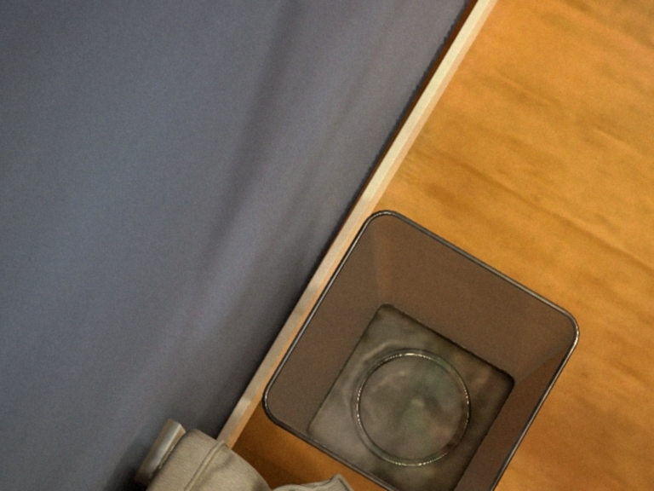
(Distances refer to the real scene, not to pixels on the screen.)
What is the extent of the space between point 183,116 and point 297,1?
0.188 metres

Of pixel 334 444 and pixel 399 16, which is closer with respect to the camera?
pixel 399 16

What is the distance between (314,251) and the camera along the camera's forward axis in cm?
201.3

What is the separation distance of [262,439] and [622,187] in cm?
57.8

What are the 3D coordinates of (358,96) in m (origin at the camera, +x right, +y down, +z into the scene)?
(0.033, -0.157, 1.713)

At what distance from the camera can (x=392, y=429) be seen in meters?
2.070

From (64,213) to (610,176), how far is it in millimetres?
1336

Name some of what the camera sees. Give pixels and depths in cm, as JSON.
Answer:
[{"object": "translucent grey bin", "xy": [414, 318], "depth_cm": 209.0}]

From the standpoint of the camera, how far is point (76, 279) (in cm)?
102.2

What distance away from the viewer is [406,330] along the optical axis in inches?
82.67

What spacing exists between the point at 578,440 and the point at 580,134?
40.8cm

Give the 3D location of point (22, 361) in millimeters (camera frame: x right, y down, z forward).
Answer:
(-188, 72, 1003)

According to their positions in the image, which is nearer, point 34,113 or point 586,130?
point 34,113

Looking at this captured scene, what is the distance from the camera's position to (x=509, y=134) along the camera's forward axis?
85.24 inches

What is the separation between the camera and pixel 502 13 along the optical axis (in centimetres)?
220.5

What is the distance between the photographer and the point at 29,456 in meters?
1.148

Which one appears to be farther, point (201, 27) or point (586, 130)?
point (586, 130)

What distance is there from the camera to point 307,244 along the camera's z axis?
192.4cm
